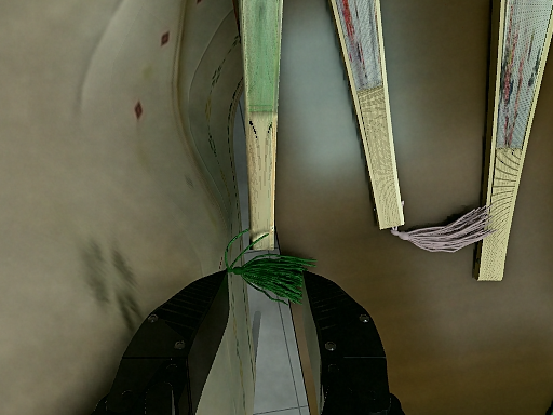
1. Which of point x=283, y=74 and point x=49, y=164 is at the greater distance from the camera?
Point x=283, y=74.
2. Compared with point x=441, y=407, is point x=129, y=61 closer to the camera? Yes or no?
Yes.
3. Looking at this photo, what's the depth of the white folding fan near x=529, y=9? Use cm.
Approximately 20.4 centimeters.
